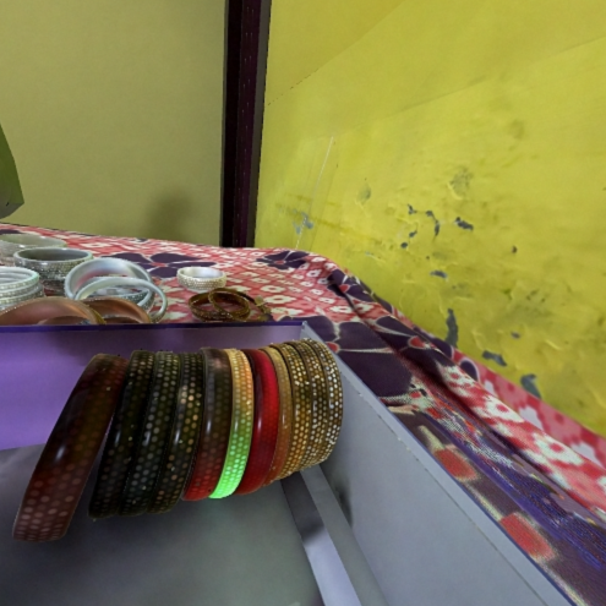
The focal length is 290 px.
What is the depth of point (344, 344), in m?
0.308
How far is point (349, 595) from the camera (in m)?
0.105
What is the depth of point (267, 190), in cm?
113.6
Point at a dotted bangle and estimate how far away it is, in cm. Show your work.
Position in the image: (230, 476)
Edge pixels: (227, 495), (241, 351)
Apparent span = sqrt((241 - 227)**2 + (495 - 351)**2) = 145 px
Actual span ~ 5.8 cm
Distance = focal length * actual span / apparent span = 290 * 5.8 / 145 = 11.6 cm
